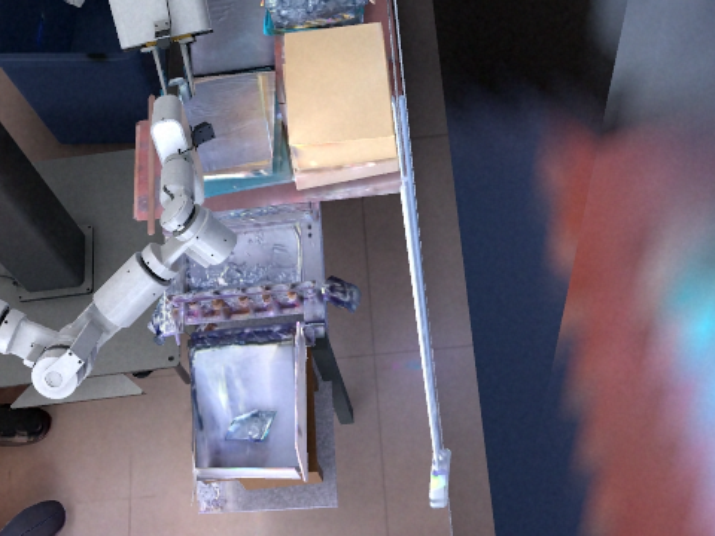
Query: Tell me if the point at (359, 78) is nearer to the camera than 14 ft.
Result: Yes.
Query: If you measured straight from the pale tan rectangular block seen at (340, 88) to the black shoe seen at (0, 432) with a ruler, what would you get?
Result: approx 4.0 ft
Query: Please tell me whether the black shoe seen at (0, 432) or the white open box seen at (301, 417) is farther from the camera.
Result: The black shoe is the more distant one.
